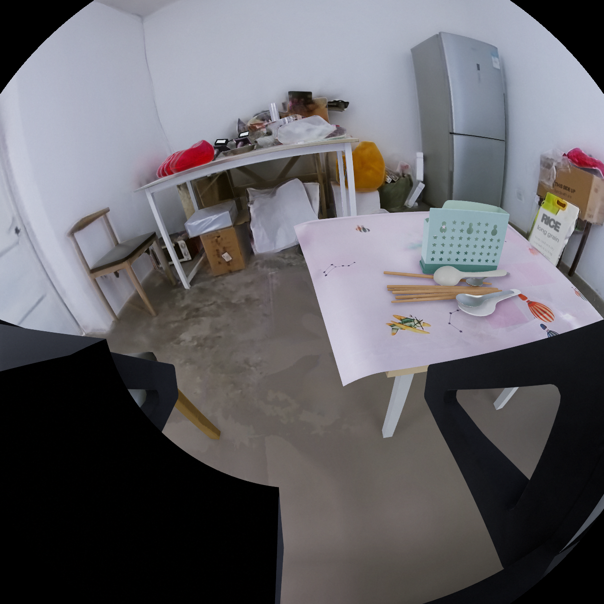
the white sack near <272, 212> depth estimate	5 ft
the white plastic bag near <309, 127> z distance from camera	3 ft
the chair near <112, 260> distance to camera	4 ft
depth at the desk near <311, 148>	3 ft
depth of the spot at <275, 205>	5 ft
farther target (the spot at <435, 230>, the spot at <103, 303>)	the spot at <103, 303>
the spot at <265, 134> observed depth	4 ft
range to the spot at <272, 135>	4 ft
